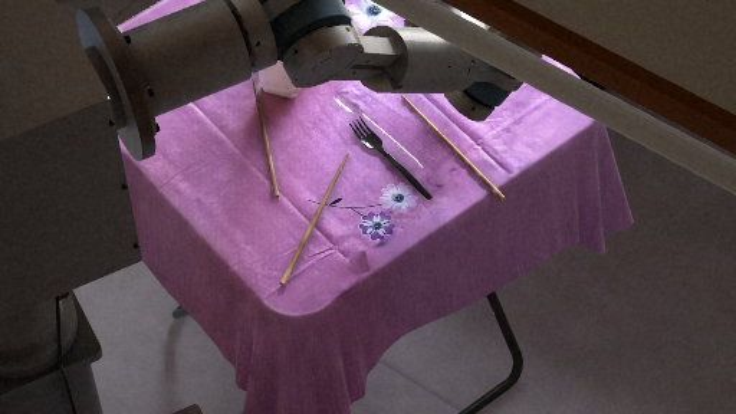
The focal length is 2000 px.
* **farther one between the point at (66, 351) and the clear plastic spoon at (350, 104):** the clear plastic spoon at (350, 104)
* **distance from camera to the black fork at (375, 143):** 3.0 m
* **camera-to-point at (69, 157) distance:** 2.0 m
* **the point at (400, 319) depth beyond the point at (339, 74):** 0.9 m
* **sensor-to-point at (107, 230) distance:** 2.1 m
